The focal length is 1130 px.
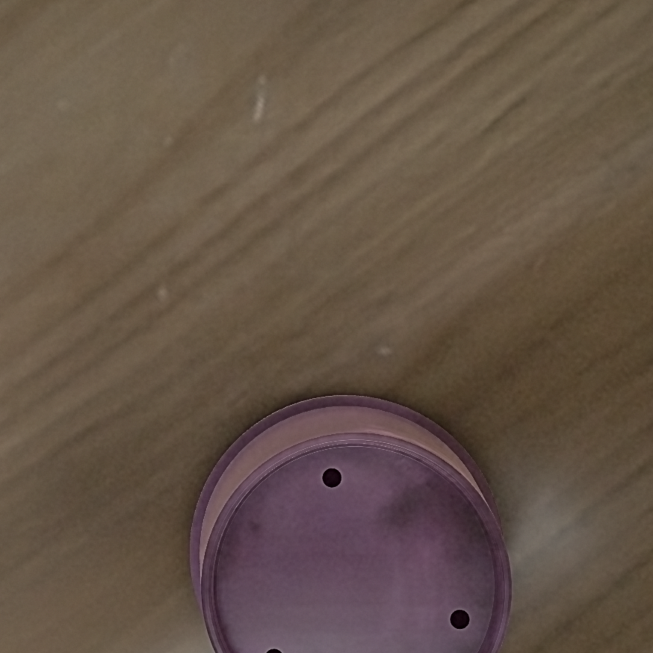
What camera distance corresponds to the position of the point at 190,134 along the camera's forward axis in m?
0.223

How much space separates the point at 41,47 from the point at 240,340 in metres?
0.070

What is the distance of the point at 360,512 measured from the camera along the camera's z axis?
182mm

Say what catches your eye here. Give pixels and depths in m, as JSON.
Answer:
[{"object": "purple round container", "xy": [394, 563], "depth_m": 0.182}]

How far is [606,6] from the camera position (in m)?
0.227

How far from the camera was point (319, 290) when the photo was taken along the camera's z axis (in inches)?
8.76

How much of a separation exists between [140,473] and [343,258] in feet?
0.190

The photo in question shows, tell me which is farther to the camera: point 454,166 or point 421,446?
point 454,166

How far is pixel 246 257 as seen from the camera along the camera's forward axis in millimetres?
222

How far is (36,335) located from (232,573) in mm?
69

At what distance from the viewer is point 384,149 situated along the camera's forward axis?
0.735 feet

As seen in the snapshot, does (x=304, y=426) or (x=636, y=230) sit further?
(x=636, y=230)

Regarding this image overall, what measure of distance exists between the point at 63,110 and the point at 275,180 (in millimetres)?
44

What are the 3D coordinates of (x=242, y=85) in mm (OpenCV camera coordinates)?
(-17, -48, 224)

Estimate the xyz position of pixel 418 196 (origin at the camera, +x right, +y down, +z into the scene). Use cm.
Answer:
(1.8, -2.6, 22.4)

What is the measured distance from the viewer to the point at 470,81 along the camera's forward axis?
0.739 ft

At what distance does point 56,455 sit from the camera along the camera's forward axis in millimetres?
220
